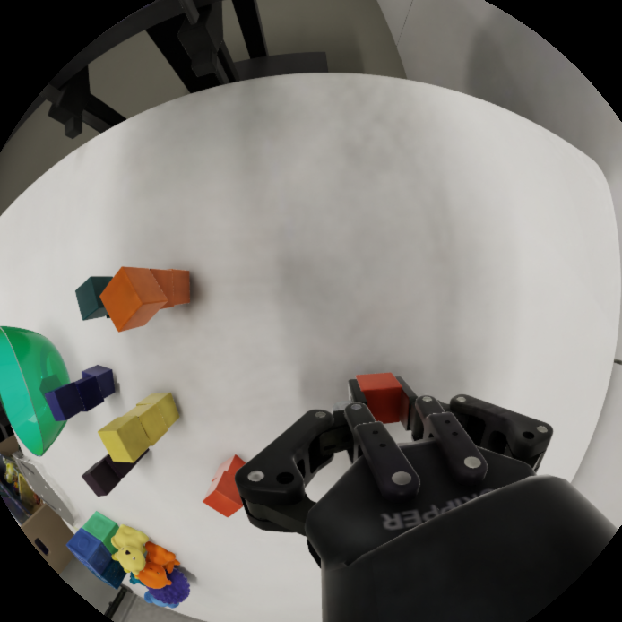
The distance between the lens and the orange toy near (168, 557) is 21 centimeters.
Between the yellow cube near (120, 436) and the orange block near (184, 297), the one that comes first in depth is the yellow cube.
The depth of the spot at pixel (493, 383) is 18 centimeters.
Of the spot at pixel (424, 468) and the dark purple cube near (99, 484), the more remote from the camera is the dark purple cube near (99, 484).
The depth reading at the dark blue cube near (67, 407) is 12 centimeters.
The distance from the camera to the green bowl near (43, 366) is 14 centimeters.
